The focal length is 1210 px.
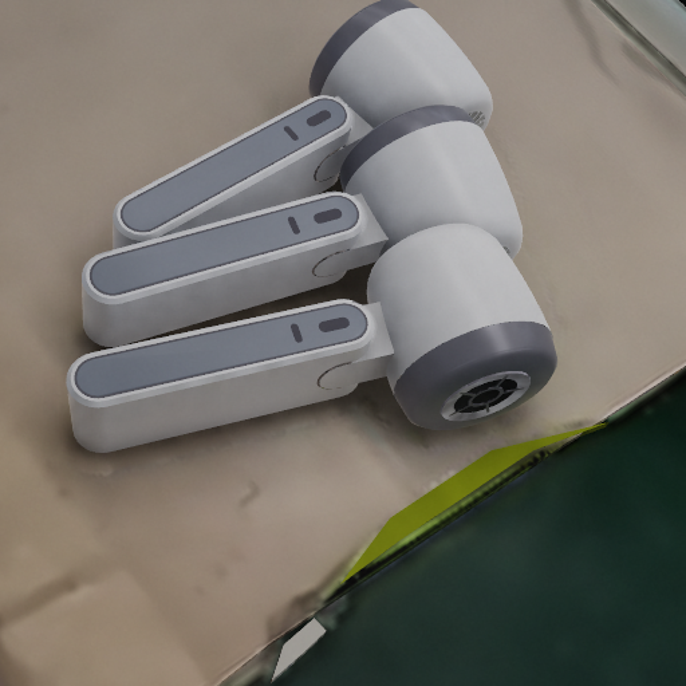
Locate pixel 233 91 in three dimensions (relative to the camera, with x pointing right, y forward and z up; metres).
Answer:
(-0.047, 0.521, 0.109)

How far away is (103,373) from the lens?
0.392 meters

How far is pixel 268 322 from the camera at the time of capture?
40.9 centimetres

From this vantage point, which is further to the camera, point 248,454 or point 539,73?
point 539,73

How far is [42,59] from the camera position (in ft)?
1.669

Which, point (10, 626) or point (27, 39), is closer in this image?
point (10, 626)

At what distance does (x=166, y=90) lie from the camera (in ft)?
1.686

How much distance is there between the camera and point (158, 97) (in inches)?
20.12

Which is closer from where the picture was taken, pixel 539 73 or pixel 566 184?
pixel 566 184

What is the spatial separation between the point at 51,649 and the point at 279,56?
28.2 cm

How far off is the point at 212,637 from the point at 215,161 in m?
0.171

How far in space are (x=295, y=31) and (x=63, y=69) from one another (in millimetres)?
108

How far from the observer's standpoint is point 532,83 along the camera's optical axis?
1.848 ft

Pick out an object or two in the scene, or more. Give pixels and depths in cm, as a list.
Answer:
- dryer (441, 173): 44.3 cm

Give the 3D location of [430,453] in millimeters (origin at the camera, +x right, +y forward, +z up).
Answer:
(32, 446, -41)

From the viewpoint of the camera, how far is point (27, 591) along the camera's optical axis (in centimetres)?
38.8

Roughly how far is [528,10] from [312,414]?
0.853 ft

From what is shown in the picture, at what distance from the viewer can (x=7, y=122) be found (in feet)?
1.598
